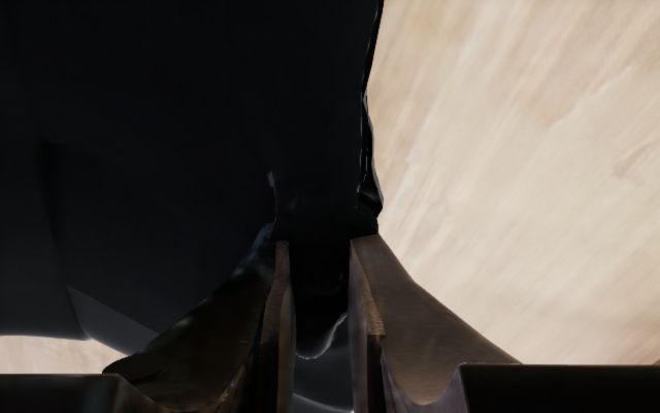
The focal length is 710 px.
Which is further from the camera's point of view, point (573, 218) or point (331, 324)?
point (573, 218)

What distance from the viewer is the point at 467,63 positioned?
0.595ft

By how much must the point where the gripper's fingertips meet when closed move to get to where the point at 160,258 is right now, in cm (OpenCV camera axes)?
(-4.0, 1.1, 2.7)

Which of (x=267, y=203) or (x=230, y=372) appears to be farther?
(x=267, y=203)

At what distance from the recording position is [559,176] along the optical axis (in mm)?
211

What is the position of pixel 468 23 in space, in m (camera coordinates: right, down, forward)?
(0.034, -0.044, 0.172)

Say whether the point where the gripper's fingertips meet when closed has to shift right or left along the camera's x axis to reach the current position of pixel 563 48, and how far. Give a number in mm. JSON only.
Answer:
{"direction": "right", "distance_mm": 60}

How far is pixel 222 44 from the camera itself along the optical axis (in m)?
0.124

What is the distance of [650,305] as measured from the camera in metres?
0.261

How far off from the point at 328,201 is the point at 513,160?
96 millimetres

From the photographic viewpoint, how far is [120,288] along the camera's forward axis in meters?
0.192

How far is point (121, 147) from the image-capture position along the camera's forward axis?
153mm

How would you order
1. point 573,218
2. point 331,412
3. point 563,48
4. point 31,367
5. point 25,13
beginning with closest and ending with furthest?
point 25,13, point 563,48, point 331,412, point 573,218, point 31,367

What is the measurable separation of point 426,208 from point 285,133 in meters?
0.109

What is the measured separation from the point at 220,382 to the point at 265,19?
65mm

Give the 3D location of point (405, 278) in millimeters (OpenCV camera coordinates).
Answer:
(12, 12, 115)

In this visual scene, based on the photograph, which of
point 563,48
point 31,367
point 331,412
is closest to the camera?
point 563,48

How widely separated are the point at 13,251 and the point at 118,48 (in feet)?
0.277

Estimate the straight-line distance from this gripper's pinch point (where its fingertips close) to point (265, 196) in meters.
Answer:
0.012

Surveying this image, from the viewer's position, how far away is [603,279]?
0.822 feet

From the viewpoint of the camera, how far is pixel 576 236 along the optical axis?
0.233m

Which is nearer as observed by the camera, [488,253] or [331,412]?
[331,412]

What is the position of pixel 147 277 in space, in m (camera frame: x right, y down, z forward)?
(-0.047, 0.018, 0.181)

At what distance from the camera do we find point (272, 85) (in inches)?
4.87

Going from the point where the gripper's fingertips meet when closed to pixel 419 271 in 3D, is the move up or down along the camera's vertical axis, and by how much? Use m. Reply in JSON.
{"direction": "down", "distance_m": 0.021}

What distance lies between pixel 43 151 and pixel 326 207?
0.077 meters

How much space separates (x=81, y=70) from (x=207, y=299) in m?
0.059
